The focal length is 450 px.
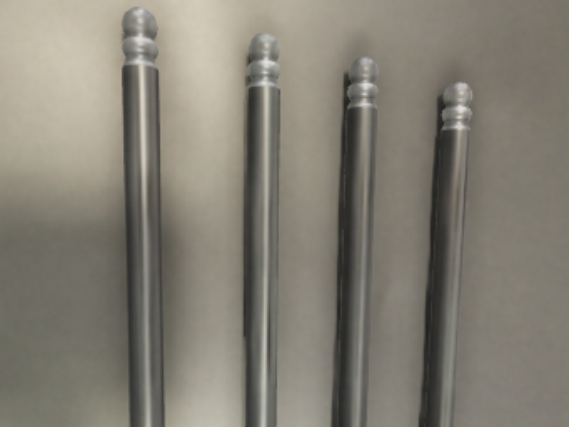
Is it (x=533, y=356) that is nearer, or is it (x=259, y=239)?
(x=259, y=239)

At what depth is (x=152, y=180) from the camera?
0.397 feet

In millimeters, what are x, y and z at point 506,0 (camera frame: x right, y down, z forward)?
(78, -74, 158)

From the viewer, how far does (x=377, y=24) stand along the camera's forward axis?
146mm

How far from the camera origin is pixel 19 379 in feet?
0.407

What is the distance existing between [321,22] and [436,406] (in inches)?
5.29

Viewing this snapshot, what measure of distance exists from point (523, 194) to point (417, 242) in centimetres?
4.6

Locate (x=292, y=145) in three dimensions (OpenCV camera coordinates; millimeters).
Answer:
(3, -21, 142)

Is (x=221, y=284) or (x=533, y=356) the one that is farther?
(x=533, y=356)

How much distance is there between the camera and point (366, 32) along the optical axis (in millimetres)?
145

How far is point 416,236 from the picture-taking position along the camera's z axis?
0.513 feet

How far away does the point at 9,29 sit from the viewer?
0.117 meters

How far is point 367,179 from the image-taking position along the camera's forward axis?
0.452 ft

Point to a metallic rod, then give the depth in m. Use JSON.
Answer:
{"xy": [149, 231], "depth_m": 0.121}

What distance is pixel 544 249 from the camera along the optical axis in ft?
0.559

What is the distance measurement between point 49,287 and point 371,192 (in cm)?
9.8

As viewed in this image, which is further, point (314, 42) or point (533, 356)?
point (533, 356)

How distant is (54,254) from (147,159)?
3.8 centimetres
